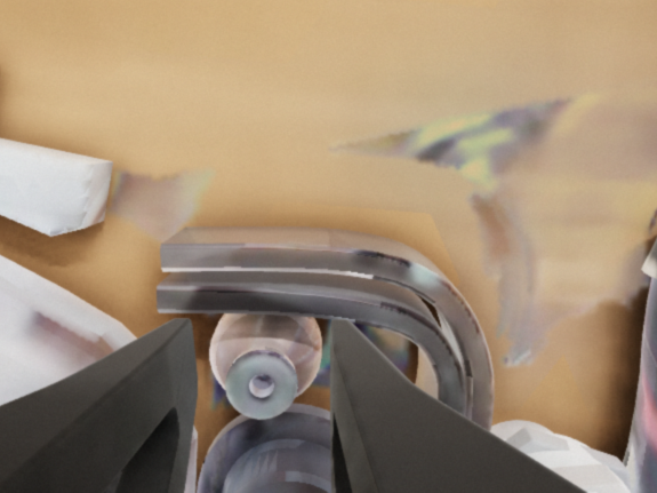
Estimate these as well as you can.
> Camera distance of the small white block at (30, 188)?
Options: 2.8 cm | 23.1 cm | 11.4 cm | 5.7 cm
11.4 cm
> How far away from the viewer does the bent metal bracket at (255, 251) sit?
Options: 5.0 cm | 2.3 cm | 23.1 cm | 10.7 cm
10.7 cm
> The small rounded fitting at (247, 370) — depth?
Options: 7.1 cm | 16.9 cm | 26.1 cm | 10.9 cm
10.9 cm
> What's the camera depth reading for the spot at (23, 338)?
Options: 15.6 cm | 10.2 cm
10.2 cm
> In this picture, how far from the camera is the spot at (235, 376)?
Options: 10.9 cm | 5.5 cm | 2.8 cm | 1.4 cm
10.9 cm
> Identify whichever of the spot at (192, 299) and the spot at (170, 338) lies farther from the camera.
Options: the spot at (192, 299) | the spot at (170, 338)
the spot at (192, 299)
